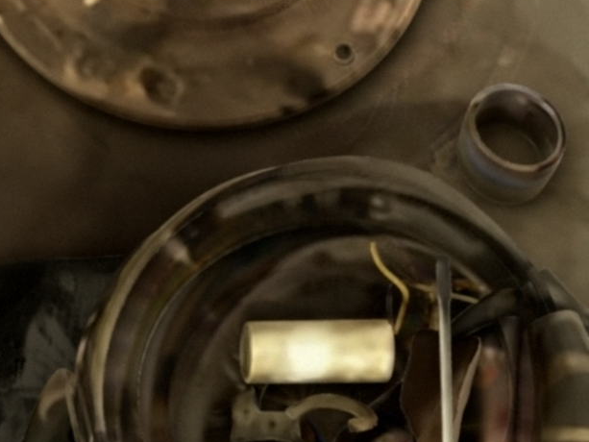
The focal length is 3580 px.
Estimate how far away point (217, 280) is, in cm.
159.7
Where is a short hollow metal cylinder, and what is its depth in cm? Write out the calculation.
Pixel: (507, 146)
Edge pixels: (483, 196), (535, 92)
Apparent span = √((535 - 483)² + (196 - 92)²) = 116 px
Physical span ≈ 5.5 cm
Depth = focal length × physical span / apparent span = 3580 × 5.5 / 116 = 169.7 cm
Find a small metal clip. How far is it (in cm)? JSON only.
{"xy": [264, 422], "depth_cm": 156.5}
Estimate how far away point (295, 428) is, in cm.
155.6
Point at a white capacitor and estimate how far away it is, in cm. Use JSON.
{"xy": [284, 353], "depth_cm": 157.3}
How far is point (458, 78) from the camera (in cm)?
167.6
